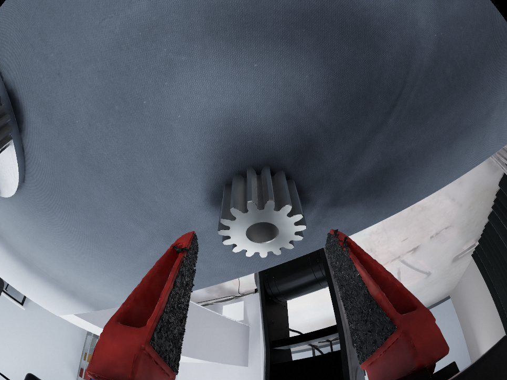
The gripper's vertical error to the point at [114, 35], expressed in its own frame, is 10.1cm up.
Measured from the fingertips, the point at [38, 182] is 17.1cm away.
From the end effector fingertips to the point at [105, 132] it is 9.9cm.
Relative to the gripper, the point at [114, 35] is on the left.
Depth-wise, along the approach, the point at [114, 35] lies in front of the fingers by 0.7cm.
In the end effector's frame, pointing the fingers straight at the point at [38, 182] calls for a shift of 16.6cm left and 2.9cm up.
